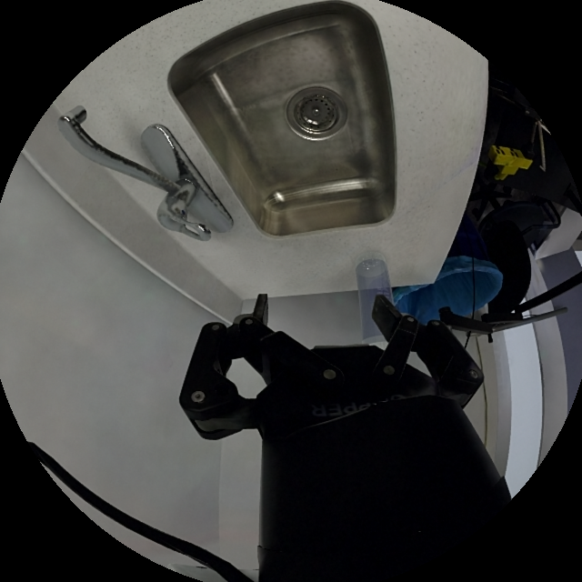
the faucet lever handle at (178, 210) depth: 24 centimetres.
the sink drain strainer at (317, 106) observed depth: 30 centimetres.
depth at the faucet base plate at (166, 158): 23 centimetres.
